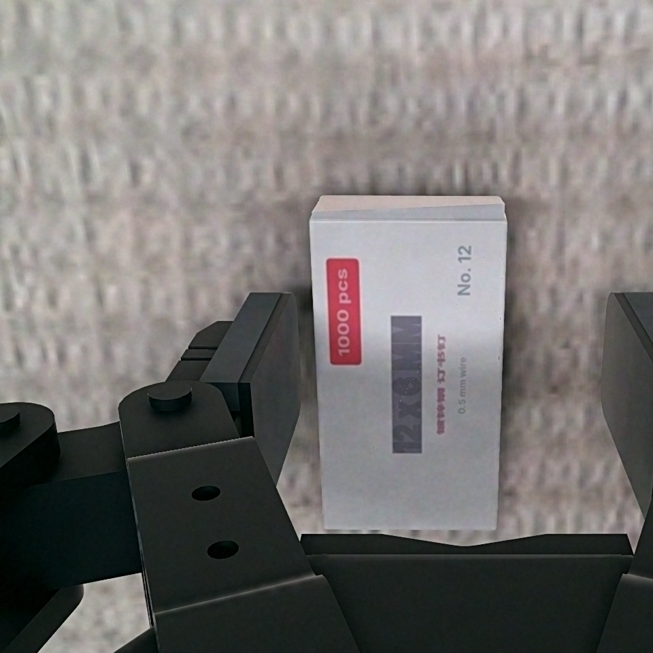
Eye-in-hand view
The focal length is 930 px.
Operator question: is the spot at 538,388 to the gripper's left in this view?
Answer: No.
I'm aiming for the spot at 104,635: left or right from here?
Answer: left
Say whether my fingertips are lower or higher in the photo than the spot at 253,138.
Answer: Lower.
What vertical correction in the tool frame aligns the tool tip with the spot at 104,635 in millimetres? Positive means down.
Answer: 68
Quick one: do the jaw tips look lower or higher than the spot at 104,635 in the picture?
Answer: Higher.
